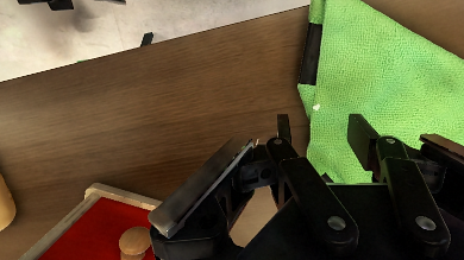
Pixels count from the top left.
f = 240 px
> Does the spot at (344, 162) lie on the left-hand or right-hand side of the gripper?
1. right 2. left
1
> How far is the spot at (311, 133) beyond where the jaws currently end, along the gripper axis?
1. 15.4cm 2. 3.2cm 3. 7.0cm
2
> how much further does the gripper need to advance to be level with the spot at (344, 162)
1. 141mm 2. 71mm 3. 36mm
3
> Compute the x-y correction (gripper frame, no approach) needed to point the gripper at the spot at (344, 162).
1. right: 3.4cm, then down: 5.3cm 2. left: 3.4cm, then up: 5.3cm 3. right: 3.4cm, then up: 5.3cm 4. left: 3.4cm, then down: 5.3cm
1
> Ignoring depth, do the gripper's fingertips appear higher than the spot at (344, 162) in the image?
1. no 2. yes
2
